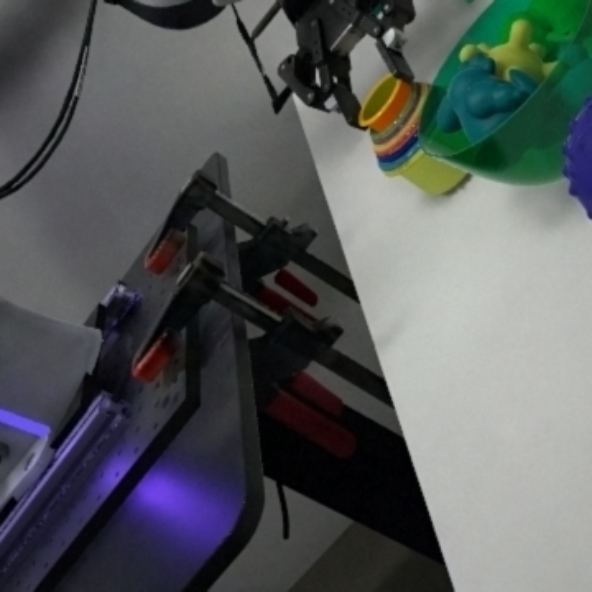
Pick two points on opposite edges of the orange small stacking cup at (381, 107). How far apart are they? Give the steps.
Real size ~ 4.2 cm
Edge pixels: (369, 126), (400, 80)
Size in the image = sqrt((400 - 369)**2 + (126 - 80)**2) = 55 px
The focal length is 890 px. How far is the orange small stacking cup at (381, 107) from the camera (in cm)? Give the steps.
Distance from the camera = focal length * real size / size in the image = 890 * 4.2 / 55 = 68.0 cm
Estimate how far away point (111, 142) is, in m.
1.314
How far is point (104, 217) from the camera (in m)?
1.369
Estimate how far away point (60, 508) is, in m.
0.708
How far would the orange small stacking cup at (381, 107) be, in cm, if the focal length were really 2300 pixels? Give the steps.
Distance from the camera = focal length * real size / size in the image = 2300 * 4.2 / 55 = 175.6 cm
